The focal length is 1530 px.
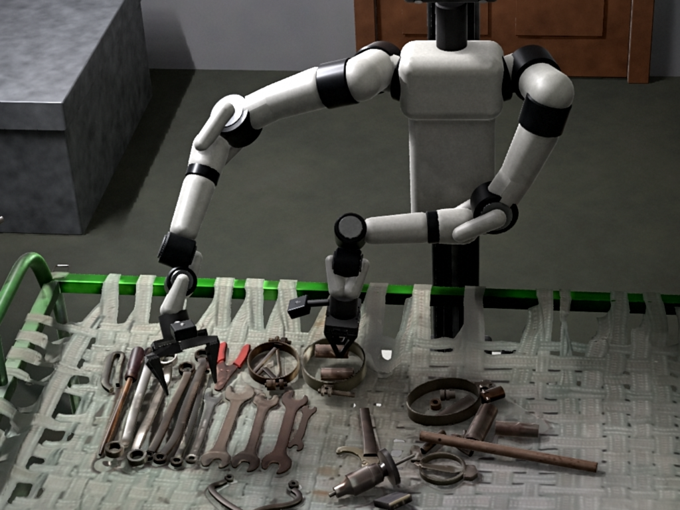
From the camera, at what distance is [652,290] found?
414.9 centimetres

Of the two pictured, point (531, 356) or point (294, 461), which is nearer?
point (294, 461)

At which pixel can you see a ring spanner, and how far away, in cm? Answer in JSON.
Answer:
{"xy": [182, 418], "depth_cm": 296.1}

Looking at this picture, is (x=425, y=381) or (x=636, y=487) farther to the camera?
(x=425, y=381)

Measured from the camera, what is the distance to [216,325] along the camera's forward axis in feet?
10.54

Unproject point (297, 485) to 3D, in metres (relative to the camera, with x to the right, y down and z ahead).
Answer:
(-0.079, 0.423, 2.814)

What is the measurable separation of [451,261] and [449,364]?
309 mm

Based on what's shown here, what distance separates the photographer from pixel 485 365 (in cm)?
307.8

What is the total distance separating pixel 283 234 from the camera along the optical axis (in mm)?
4479

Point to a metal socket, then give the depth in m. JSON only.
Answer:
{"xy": [503, 428], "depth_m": 2.905}

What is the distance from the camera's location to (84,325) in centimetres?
322.1

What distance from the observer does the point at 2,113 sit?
431.2cm

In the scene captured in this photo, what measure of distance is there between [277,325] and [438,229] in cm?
44.2

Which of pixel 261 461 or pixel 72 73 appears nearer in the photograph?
pixel 261 461

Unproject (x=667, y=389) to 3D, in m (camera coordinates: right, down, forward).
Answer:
(0.638, 0.262, 2.986)

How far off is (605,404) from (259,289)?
2.539 feet

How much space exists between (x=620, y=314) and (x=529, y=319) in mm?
186

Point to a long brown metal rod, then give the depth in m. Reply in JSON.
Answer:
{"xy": [570, 461], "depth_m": 2.811}

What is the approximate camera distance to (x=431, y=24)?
9.879 feet

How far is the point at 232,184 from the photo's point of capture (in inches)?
186.34
